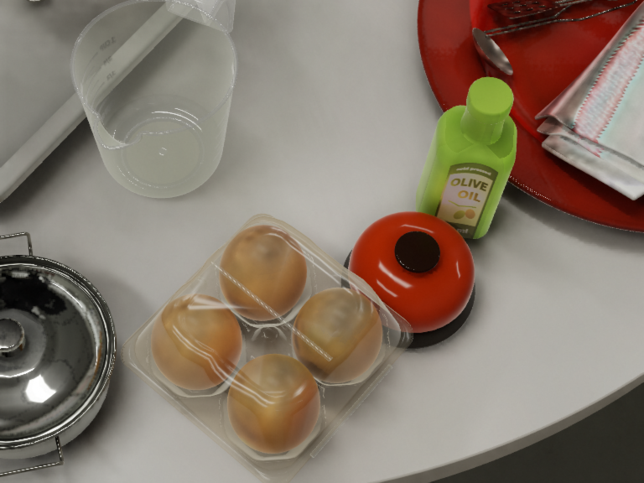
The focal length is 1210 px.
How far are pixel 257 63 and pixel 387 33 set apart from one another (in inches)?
3.18

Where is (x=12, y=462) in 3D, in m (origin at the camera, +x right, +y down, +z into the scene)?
(-0.151, 0.108, 0.591)

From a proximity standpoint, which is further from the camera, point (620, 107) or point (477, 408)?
point (620, 107)

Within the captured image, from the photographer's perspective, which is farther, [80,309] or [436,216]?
[436,216]

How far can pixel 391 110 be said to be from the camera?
27.51 inches

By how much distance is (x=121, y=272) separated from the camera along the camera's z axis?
641mm

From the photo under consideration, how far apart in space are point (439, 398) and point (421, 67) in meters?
0.206

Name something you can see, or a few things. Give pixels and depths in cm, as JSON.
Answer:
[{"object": "steel pot", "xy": [12, 453], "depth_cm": 57.7}, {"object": "metal utensil", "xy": [481, 39], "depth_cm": 71.0}, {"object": "clear measuring cup", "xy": [144, 85], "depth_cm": 67.2}, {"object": "green bottle", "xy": [475, 154], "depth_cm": 58.7}]

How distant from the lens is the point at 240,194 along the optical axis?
66.7 cm

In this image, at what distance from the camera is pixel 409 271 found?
605 millimetres

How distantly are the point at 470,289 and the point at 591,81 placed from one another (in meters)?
0.150

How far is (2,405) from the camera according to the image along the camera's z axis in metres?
0.559

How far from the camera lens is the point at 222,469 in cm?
59.6

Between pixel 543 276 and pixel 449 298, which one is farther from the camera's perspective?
pixel 543 276

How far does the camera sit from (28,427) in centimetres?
55.9

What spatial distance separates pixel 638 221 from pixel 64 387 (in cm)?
31.2

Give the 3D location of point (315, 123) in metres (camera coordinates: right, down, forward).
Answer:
(-0.004, -0.067, 0.691)

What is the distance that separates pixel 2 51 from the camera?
693mm
